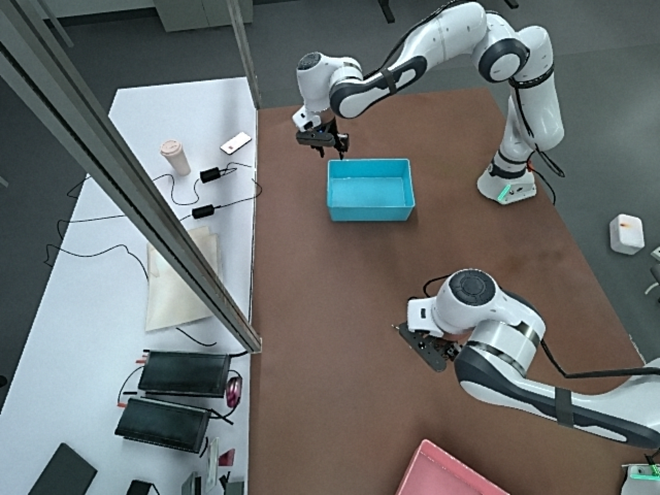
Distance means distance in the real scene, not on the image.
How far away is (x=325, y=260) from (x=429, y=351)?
62.8 centimetres

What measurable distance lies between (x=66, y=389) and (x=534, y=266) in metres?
1.597

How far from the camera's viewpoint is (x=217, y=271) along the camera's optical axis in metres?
1.235

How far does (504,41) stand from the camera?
0.814 meters

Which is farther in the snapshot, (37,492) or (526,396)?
(37,492)

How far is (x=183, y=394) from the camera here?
1.032m

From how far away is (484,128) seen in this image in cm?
158.1

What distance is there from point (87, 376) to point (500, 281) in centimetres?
139.7

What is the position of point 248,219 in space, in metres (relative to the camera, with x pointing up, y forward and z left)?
(0.114, 1.368, 0.330)

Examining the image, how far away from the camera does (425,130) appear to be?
1.590 metres

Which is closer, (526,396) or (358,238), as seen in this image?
(526,396)

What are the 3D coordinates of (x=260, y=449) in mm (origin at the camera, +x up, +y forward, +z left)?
(-564, 950, 195)

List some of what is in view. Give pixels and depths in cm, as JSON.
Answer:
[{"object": "cup", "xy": [182, 169], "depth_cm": 146.5}, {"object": "smartphone", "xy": [229, 149], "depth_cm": 157.1}, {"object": "white box", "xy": [626, 225], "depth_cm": 201.2}, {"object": "blue box", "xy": [356, 187], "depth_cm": 142.2}]

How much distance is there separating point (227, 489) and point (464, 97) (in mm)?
1862

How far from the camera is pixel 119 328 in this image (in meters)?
1.152

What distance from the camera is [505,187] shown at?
128.3 centimetres

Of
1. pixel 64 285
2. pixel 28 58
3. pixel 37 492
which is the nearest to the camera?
pixel 28 58

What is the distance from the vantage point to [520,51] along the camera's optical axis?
0.817 metres
